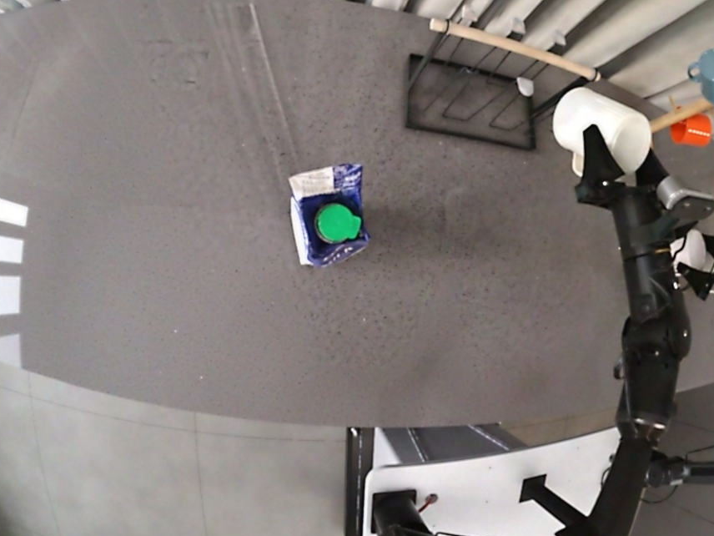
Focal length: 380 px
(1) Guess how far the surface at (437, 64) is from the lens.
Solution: About 540 mm.
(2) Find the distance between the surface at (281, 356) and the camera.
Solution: About 491 mm.
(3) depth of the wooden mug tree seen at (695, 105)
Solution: About 419 mm.
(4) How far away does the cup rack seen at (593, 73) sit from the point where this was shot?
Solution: About 386 mm.
